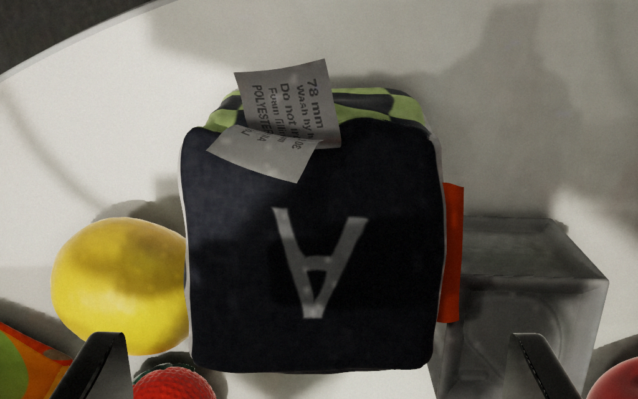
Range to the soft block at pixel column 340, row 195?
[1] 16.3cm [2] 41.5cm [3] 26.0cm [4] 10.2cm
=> 1
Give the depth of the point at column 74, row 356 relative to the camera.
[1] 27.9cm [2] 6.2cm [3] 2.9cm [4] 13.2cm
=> 1
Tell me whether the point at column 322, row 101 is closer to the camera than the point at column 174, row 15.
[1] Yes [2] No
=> 1
